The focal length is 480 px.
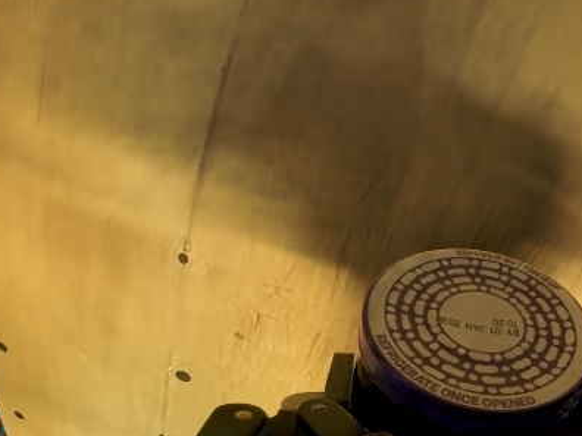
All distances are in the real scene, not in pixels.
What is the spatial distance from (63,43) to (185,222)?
0.294 ft

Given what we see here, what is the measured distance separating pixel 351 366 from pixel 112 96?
13.3 cm

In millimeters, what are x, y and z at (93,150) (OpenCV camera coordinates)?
(-82, -29, 186)

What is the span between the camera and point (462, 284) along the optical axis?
130 mm

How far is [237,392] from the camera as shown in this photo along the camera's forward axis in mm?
244

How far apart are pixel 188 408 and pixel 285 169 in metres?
0.162

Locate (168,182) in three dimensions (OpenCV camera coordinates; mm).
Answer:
(-50, -15, 188)

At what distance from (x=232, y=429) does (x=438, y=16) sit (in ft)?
0.448

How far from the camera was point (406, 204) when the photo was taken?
17.7 centimetres

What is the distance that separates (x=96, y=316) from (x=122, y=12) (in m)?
0.151

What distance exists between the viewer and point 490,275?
13.3 centimetres

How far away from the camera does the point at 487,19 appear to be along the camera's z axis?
139mm

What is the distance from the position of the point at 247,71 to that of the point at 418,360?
112 mm

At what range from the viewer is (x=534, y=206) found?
0.167 meters

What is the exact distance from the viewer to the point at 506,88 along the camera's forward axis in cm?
14.9

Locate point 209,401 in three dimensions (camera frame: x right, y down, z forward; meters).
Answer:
(-0.048, 0.102, 0.251)

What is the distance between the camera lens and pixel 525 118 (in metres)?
0.152

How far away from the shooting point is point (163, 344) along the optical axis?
0.234m
